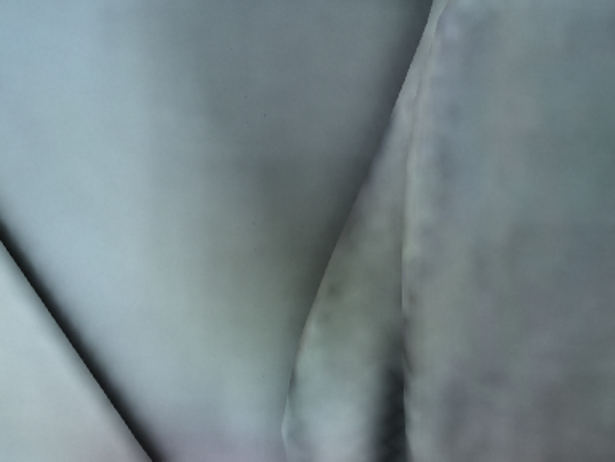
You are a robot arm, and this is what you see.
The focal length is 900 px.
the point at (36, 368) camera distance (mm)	107
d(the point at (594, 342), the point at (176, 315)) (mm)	49
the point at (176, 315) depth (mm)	110
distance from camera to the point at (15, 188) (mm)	104
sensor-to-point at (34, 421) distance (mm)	110
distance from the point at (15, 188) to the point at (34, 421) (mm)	29
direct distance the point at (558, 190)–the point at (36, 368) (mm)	63
